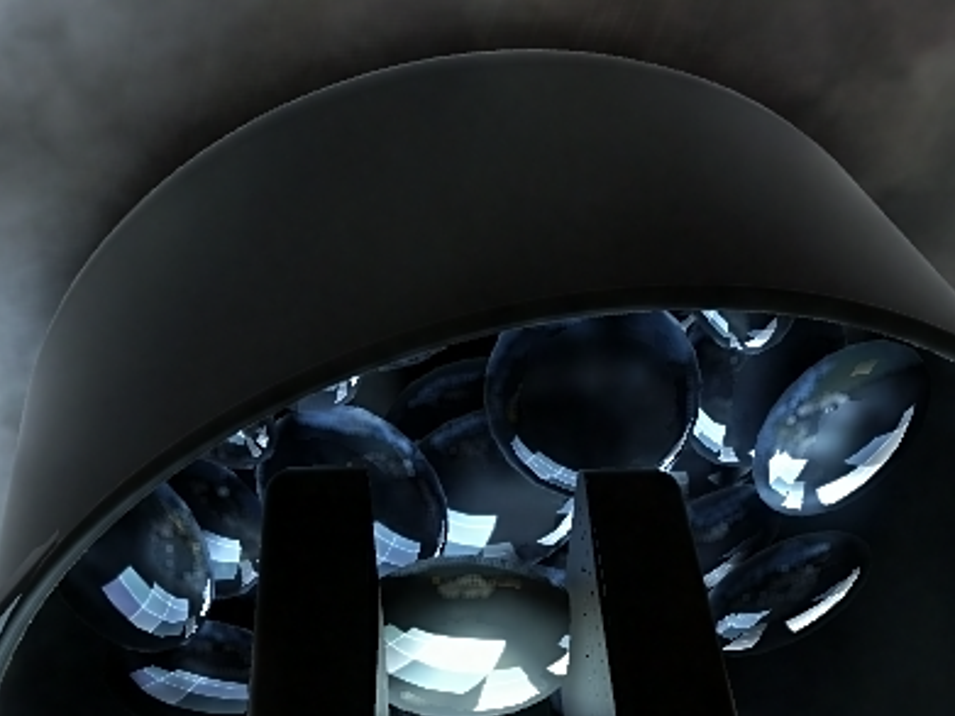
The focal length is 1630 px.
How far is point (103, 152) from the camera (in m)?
0.132
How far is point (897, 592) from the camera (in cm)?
14.9
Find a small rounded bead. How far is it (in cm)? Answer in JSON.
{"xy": [467, 631], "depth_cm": 11.1}
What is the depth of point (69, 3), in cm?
12.3
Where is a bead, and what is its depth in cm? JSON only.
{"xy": [819, 428], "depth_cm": 13.0}
